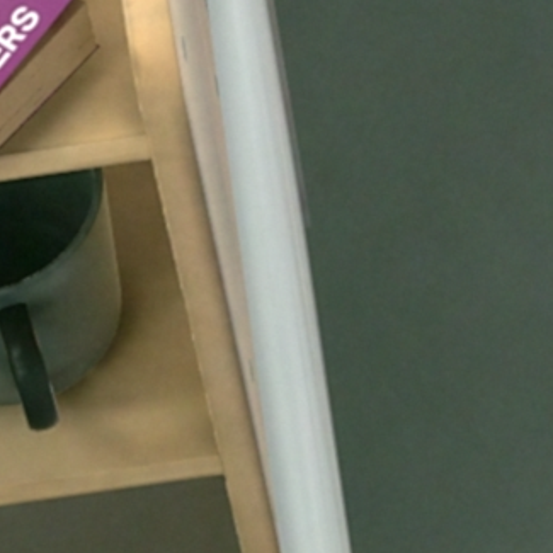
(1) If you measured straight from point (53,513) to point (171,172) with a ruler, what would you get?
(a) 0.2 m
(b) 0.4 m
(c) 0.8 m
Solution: (b)
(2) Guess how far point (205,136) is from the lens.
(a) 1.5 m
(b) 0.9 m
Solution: (a)
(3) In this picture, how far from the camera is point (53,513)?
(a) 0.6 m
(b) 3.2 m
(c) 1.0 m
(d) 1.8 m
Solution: (d)
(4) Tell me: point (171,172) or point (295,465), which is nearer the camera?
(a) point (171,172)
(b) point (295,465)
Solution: (b)
